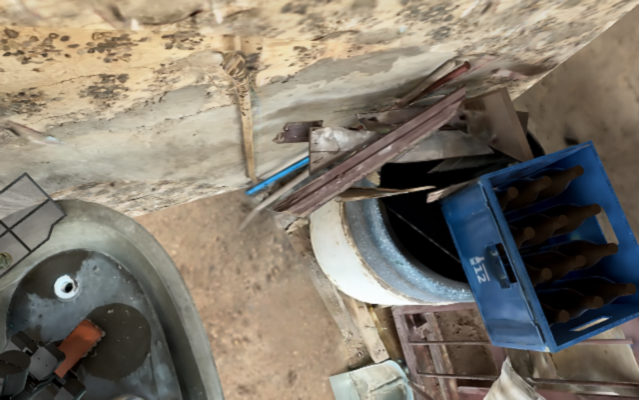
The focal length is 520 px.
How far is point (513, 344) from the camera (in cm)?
117.3
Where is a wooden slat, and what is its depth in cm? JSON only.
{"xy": [376, 345], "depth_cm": 202.4}
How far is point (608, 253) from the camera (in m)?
1.107
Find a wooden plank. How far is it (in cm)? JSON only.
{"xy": [312, 194], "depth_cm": 117.0}
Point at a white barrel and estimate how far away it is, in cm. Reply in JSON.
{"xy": [326, 239], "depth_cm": 175.5}
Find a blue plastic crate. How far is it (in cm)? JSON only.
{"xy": [551, 243], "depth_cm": 135.1}
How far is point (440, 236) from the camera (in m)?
1.306
